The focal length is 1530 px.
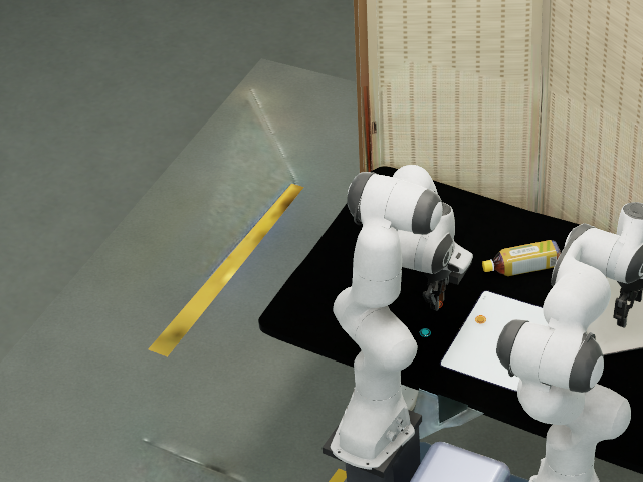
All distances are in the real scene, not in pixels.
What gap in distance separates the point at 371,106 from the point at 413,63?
0.628 ft

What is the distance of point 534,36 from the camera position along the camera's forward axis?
4212 millimetres

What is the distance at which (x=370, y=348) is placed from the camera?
3.52 metres

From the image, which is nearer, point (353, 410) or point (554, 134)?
point (353, 410)

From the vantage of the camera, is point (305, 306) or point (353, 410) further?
point (305, 306)

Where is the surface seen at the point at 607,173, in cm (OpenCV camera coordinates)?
(79.1, -18.8, 424.6)

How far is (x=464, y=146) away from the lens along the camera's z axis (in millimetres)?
4494

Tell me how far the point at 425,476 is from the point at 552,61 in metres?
1.26

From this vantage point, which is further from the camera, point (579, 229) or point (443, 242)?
point (443, 242)

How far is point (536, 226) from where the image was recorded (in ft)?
14.14

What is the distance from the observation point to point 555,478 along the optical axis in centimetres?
349.4

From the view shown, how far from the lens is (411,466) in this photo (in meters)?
3.91

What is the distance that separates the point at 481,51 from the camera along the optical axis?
4.25 meters

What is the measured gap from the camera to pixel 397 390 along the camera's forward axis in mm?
3686

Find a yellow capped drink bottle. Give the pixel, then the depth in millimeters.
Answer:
(528, 257), 4136 millimeters

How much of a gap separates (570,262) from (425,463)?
2.383ft

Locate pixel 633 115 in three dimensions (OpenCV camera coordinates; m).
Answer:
(0.818, -0.328, 4.019)

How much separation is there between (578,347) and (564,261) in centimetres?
26.6
